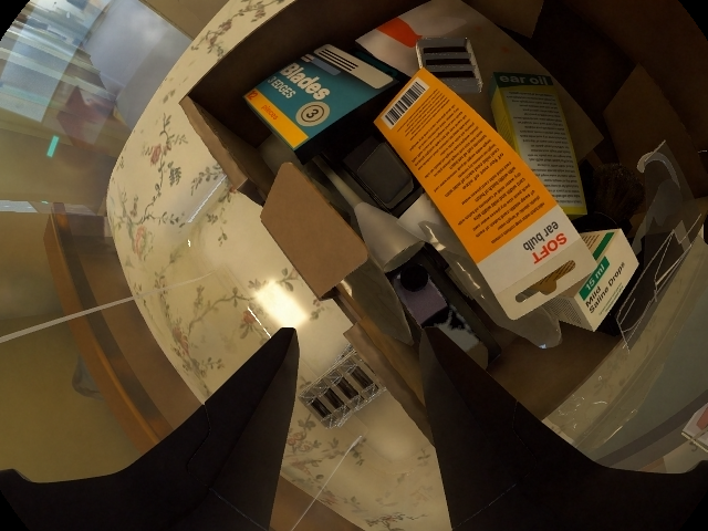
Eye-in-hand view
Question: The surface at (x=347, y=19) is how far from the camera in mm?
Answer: 169 mm.

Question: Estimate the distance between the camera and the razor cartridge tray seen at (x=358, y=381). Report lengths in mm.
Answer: 204 mm.

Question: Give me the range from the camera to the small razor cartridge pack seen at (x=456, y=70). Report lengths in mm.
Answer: 171 mm.

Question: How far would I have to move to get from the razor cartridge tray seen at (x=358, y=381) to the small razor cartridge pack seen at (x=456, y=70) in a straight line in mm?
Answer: 244 mm.

